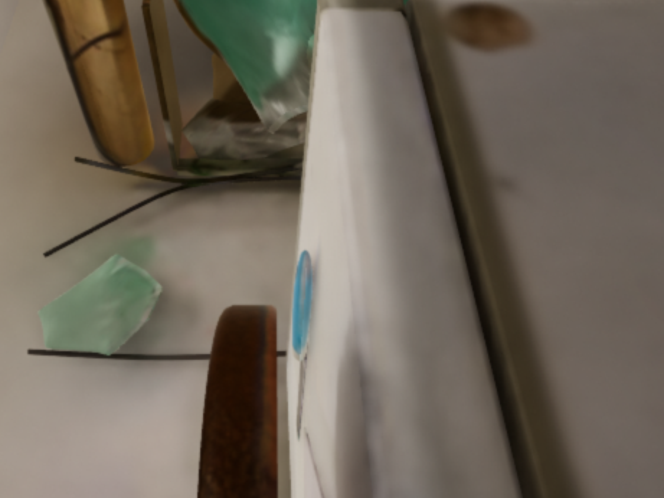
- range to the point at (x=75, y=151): 40.6 in.
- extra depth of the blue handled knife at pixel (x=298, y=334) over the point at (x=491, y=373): 7.6 in.
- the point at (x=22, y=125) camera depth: 41.6 in.
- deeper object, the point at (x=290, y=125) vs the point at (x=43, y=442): The point at (x=290, y=125).
